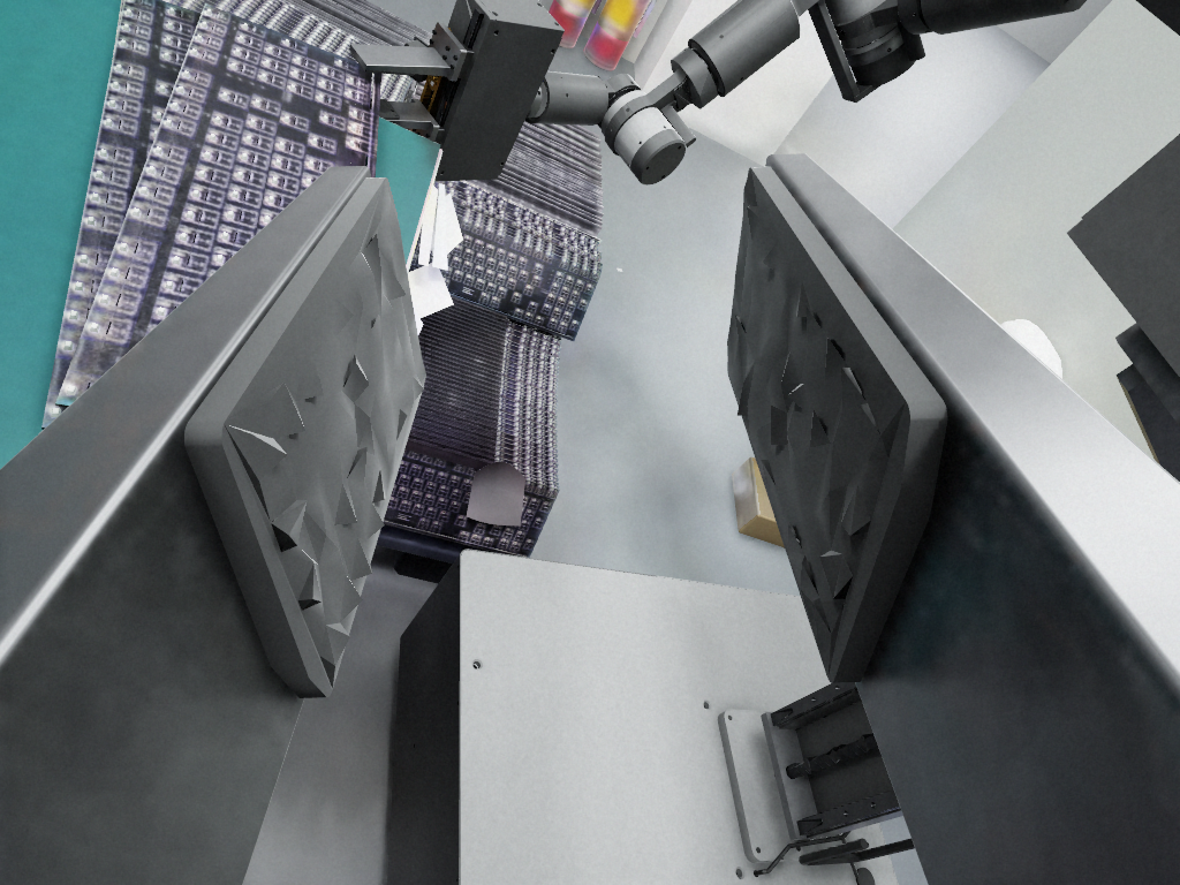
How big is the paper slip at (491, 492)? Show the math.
Real size ≈ 7.5 cm
Edges: (471, 490), (523, 496)
Size in the image = √((523 − 471)² + (496 − 490)²) = 52 px
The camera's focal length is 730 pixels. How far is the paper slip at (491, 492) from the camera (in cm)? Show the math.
Distance = focal length × real size ÷ size in the image = 730 × 7.5 ÷ 52 = 105.3 cm
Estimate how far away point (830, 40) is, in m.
0.758
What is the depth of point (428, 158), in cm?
55.8
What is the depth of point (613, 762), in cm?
82.7
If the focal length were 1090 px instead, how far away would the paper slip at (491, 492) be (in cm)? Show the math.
Distance = focal length × real size ÷ size in the image = 1090 × 7.5 ÷ 52 = 157.2 cm
